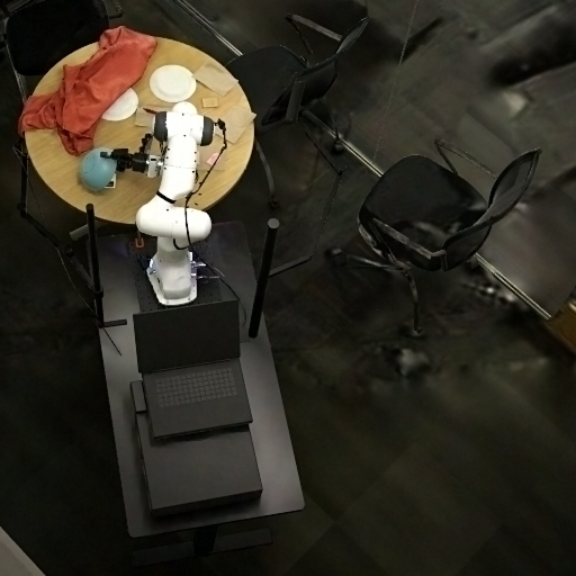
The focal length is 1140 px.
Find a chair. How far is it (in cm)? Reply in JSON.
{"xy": [456, 217], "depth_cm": 487.0}
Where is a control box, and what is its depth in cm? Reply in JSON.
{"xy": [198, 462], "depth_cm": 382.8}
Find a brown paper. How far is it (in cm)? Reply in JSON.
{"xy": [239, 118], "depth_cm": 467.0}
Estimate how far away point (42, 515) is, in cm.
456.8
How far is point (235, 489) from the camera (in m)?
3.799
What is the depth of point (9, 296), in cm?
499.0
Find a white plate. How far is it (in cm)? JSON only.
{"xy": [165, 88], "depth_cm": 469.0}
